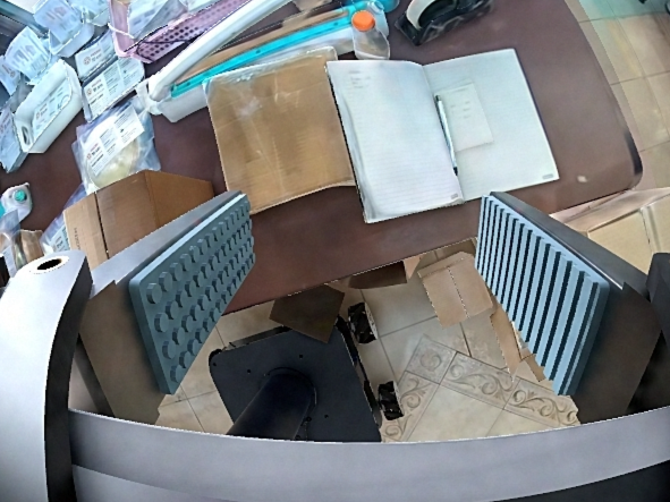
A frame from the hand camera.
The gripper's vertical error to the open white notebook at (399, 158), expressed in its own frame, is 2.8 cm down.
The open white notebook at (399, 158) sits 51.8 cm from the camera.
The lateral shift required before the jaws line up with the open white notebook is 5.4 cm right.
